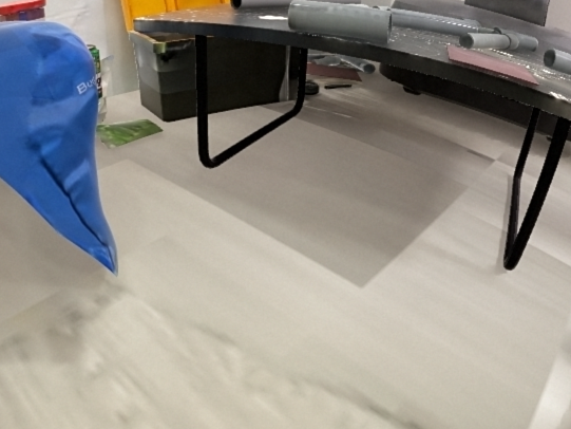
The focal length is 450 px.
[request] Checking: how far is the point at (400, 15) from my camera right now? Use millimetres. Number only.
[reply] 566
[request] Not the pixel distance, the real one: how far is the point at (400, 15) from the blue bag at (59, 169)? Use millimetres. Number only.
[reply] 477
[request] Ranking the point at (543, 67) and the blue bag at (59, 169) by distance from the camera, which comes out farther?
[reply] point at (543, 67)
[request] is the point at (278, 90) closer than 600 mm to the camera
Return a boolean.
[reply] False
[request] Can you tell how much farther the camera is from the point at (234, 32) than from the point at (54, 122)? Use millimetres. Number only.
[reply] 87
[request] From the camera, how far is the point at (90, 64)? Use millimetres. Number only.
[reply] 455
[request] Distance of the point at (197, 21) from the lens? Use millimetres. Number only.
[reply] 488
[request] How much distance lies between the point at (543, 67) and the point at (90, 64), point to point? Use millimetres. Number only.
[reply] 557
